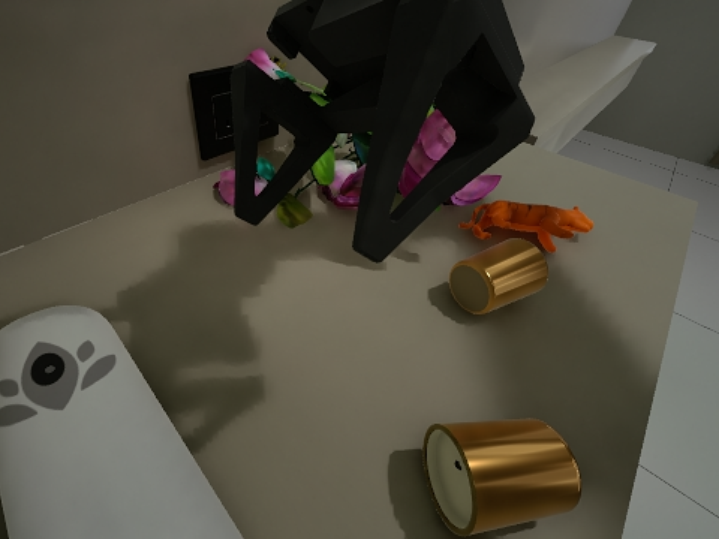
The z-distance from the camera to the gold candle at (513, 467) is 193 mm.
Measured from the camera, the surface at (676, 334) is 1573 mm away.
The range from the camera to the surface at (216, 521) is 152 mm.
Compared with the surface at (128, 461), the surface at (613, 271) is farther from the lens by 264 mm.
By my estimate, the orange toy tiger at (542, 225) is 416 mm from the camera.
